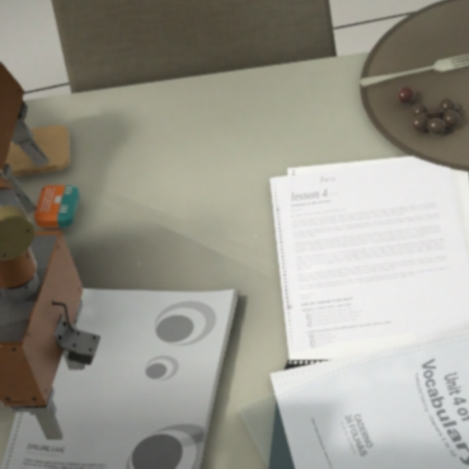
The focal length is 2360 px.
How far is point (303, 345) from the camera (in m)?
2.566
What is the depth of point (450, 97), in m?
2.838
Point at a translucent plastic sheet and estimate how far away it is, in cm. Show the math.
Position in the image: (262, 418)
Edge pixels: (253, 440), (284, 430)
Size in pixels = sqrt((284 - 253)**2 + (440 - 430)**2) = 33 px
Real size ~ 3.5 cm
Depth = focal length * real size / size in pixels = 2360 * 3.5 / 33 = 250.3 cm
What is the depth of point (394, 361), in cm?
252.9
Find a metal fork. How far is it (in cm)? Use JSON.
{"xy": [369, 81], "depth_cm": 286.9}
